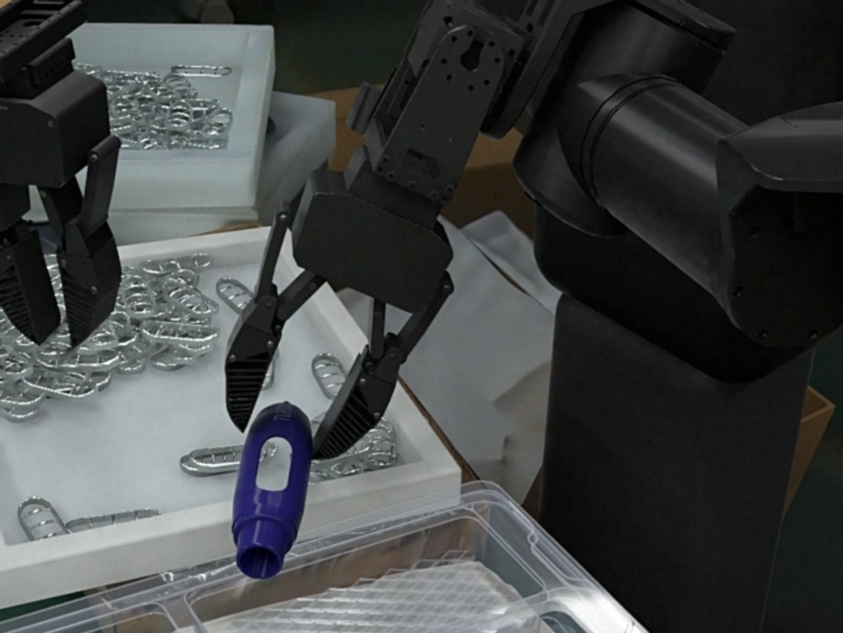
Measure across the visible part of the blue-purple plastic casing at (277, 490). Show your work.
Actual span ≈ 3.7 cm
Endpoints: (236, 484), (305, 495)
Apparent span = √((305 − 236)² + (495 − 484)²) = 70 px
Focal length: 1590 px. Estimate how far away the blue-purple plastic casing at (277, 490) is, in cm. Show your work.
Depth = focal length × actual span / apparent span = 1590 × 3.7 / 70 = 84.0 cm
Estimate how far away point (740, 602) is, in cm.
132.1
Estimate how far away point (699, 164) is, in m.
0.74
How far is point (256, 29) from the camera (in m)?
1.47
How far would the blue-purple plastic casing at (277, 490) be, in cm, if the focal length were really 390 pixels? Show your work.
Depth = focal length × actual span / apparent span = 390 × 3.7 / 70 = 20.6 cm
